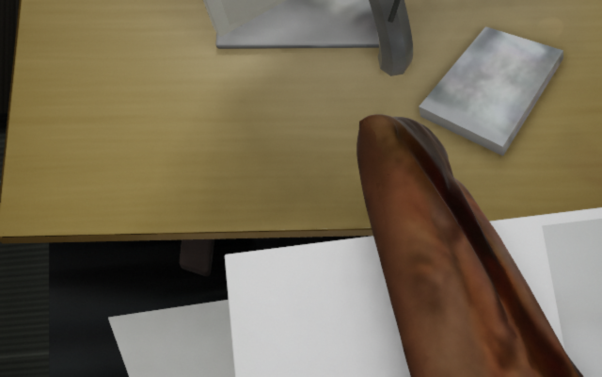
whether the grey rectangular slab at column 489, row 104 is farther from the viewer than pixel column 44, row 333
(yes/no)
no
In three-dimensional space, how far apart are pixel column 354, row 83 and pixel column 308, row 150? (Unit: feet) Leave out the unit.
0.4
Determine the distance from pixel column 498, row 4 to the grey rectangular slab at column 489, row 104. (Unit: feet) Leave out the unit.
0.5
What depth would a depth sensor at the camera report for pixel column 20, row 346? (Unit: feet) Leave out the unit.
7.5
